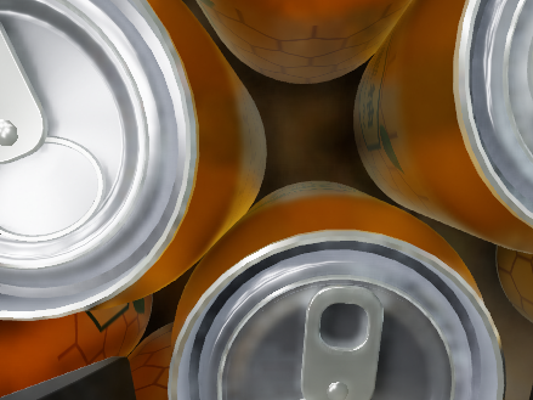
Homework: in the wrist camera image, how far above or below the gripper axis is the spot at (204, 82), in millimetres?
52 millimeters up
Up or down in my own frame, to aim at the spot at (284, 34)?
up
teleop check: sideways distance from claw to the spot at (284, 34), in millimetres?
9 millimeters left
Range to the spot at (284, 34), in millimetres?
87 millimeters
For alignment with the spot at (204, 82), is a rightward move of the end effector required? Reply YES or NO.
NO
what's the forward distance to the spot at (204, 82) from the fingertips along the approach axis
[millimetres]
8 millimeters
